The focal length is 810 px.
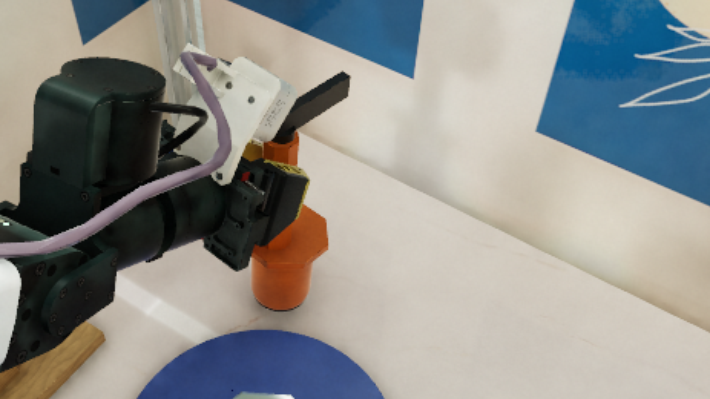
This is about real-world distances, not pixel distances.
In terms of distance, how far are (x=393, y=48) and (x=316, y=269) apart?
21.9cm

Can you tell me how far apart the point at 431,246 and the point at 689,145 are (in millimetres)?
254

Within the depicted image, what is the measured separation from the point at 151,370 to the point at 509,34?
414 mm

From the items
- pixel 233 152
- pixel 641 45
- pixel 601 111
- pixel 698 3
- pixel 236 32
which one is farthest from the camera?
pixel 236 32

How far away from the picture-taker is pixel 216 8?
2.815 ft

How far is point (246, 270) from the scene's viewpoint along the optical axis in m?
0.765

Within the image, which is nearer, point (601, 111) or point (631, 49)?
point (631, 49)

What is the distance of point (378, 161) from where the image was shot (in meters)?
0.870

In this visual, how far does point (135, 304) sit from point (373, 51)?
1.061 ft

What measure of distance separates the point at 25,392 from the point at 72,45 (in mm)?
325

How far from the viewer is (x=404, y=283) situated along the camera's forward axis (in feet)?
2.507

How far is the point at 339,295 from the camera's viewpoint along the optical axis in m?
0.751

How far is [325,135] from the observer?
0.891 meters

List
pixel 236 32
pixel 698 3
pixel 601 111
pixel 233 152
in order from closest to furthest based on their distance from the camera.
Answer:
pixel 233 152 < pixel 698 3 < pixel 601 111 < pixel 236 32

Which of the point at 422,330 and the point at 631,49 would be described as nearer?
the point at 631,49

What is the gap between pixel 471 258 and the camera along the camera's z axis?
0.788 metres

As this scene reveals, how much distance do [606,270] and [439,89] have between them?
0.237m

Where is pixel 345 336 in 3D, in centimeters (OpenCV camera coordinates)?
(-0.8, 12.2, 72.1)

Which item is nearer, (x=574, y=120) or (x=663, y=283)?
(x=574, y=120)

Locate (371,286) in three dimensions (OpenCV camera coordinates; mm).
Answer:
(16, 81, 760)

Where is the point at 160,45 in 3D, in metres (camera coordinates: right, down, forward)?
(-0.212, -0.168, 0.879)

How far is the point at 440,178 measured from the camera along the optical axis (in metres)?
0.833

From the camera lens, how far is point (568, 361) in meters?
0.715
